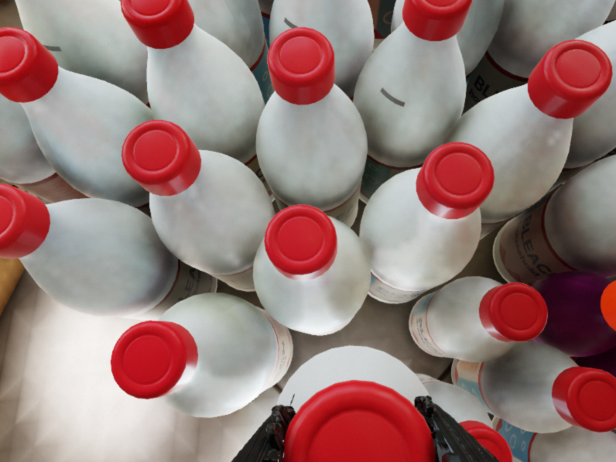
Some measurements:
How far is the point at <393, 20> from me, looking through this camera?
29.2 centimetres.
How far is the point at <203, 57> from me, looking through this camera?
22.7 centimetres.
How far is the point at <99, 131> from me, looking through this camera?
23.7 centimetres.
